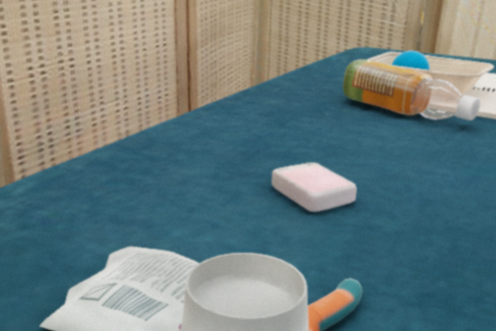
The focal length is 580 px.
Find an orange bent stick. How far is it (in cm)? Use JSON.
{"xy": [347, 296], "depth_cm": 39.4}
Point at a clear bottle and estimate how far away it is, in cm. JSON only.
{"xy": [415, 90], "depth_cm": 82.1}
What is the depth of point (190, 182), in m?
0.616
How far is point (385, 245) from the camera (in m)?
0.492
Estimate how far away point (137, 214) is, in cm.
54.3
